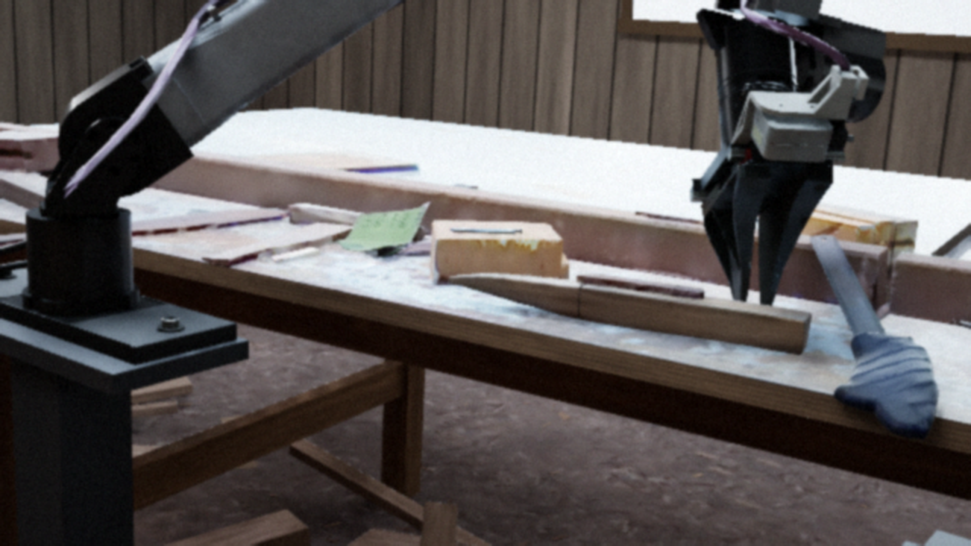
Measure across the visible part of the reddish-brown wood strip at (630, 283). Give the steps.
Physical size ≈ 9.4 cm
Edge pixels: (576, 276), (703, 294)
Apparent size = √((703 - 576)² + (294 - 276)²) = 128 px
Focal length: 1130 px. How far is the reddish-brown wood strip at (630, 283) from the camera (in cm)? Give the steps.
Depth = focal length · physical size / apparent size = 1130 · 9.4 / 128 = 83.0 cm
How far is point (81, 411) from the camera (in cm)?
70.5
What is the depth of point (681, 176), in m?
1.638
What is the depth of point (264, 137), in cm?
185.7
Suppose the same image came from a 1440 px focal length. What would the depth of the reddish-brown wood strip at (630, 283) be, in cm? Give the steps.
Depth = focal length · physical size / apparent size = 1440 · 9.4 / 128 = 105.8 cm
